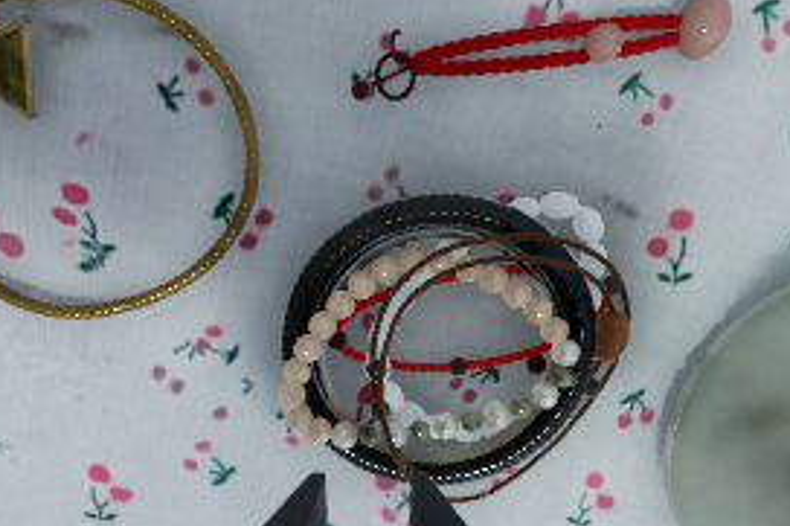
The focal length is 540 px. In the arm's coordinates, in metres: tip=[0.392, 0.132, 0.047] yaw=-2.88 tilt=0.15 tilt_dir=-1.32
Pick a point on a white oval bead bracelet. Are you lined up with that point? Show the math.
White oval bead bracelet: pixel (582, 222)
Going straight down, the gripper lands at: (370, 441)
Error right in the image ≈ 0.052 m
Error up in the image ≈ 0.053 m
Image right, in the arm's axes = (cos(yaw), sin(yaw)) = (cos(-2.88), sin(-2.88)) = (-0.966, -0.259)
Image up, in the arm's axes = (-sin(yaw), cos(yaw)) = (0.259, -0.966)
Move = error right × image right + error up × image up = 0.052 × (-0.966, -0.259) + 0.053 × (0.259, -0.966) = (-0.037, -0.065) m
New position = tip + move = (0.392, 0.132) + (-0.037, -0.065) = (0.355, 0.067) m
Distance to move = √((-0.037)² + (-0.065)²) = 0.075 m
Lined up (within 0.02 m)? 0.075 ≥ 0.02, so no
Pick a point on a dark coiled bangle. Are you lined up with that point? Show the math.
Dark coiled bangle: pixel (457, 210)
Going straight down, the gripper lands at: (370, 441)
Error right in the image ≈ 0.019 m
Error up in the image ≈ 0.057 m
Image right, in the arm's axes = (cos(yaw), sin(yaw)) = (cos(-2.88), sin(-2.88)) = (-0.966, -0.259)
Image up, in the arm's axes = (-sin(yaw), cos(yaw)) = (0.259, -0.966)
Move = error right × image right + error up × image up = 0.019 × (-0.966, -0.259) + 0.057 × (0.259, -0.966) = (-0.004, -0.060) m
New position = tip + move = (0.392, 0.132) + (-0.004, -0.060) = (0.388, 0.072) m
Distance to move = √((-0.004)² + (-0.060)²) = 0.060 m
Lined up (within 0.02 m)? 0.060 ≥ 0.02, so no
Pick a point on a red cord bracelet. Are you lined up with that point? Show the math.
Red cord bracelet: pixel (707, 27)
Going straight down, the gripper lands at: (370, 441)
Error right in the image ≈ 0.072 m
Error up in the image ≈ 0.096 m
Image right, in the arm's axes = (cos(yaw), sin(yaw)) = (cos(-2.88), sin(-2.88)) = (-0.966, -0.259)
Image up, in the arm's axes = (-sin(yaw), cos(yaw)) = (0.259, -0.966)
Move = error right × image right + error up × image up = 0.072 × (-0.966, -0.259) + 0.096 × (0.259, -0.966) = (-0.045, -0.111) m
New position = tip + move = (0.392, 0.132) + (-0.045, -0.111) = (0.347, 0.021) m
Distance to move = √((-0.045)² + (-0.111)²) = 0.120 m
Lined up (within 0.02 m)? 0.120 ≥ 0.02, so no
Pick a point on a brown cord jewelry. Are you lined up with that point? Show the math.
Brown cord jewelry: pixel (608, 338)
Going straight down, the gripper lands at: (370, 441)
Error right in the image ≈ 0.061 m
Error up in the image ≈ 0.024 m
Image right, in the arm's axes = (cos(yaw), sin(yaw)) = (cos(-2.88), sin(-2.88)) = (-0.966, -0.259)
Image up, in the arm's axes = (-sin(yaw), cos(yaw)) = (0.259, -0.966)
Move = error right × image right + error up × image up = 0.061 × (-0.966, -0.259) + 0.024 × (0.259, -0.966) = (-0.053, -0.039) m
New position = tip + move = (0.392, 0.132) + (-0.053, -0.039) = (0.339, 0.093) m
Distance to move = √((-0.053)² + (-0.039)²) = 0.066 m
Lined up (within 0.02 m)? 0.066 ≥ 0.02, so no
